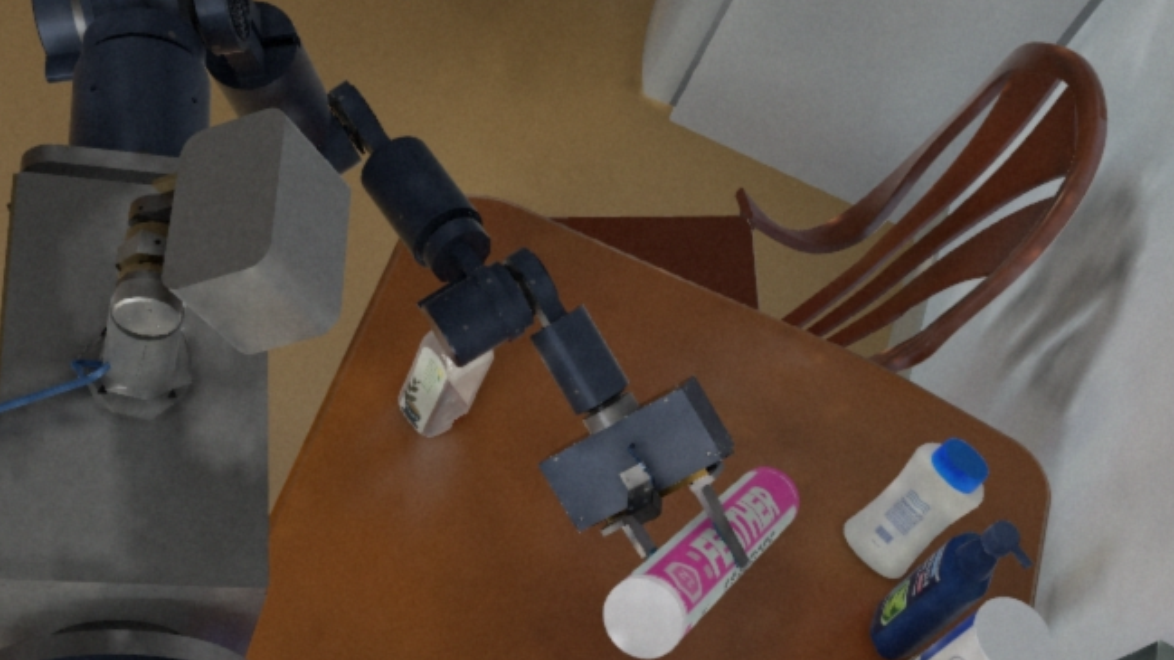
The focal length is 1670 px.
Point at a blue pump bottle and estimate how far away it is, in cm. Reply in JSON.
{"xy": [965, 583], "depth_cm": 162.7}
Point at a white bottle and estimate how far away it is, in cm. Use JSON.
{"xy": [908, 521], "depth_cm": 173.4}
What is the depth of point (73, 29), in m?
1.280
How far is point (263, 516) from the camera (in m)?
1.018
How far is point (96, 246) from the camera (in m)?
1.078
